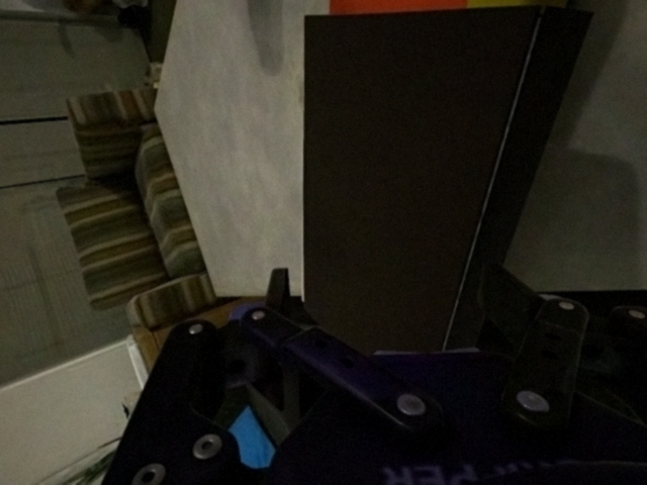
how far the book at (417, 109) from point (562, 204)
4.6 inches

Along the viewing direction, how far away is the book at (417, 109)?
6.6 inches

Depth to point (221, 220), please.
29.8 inches

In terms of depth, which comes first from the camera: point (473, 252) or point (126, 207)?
point (473, 252)

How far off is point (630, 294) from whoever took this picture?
18.2 inches

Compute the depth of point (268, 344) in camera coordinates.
3.9 inches

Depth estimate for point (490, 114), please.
5.5 inches

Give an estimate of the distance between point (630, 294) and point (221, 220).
27.6 inches

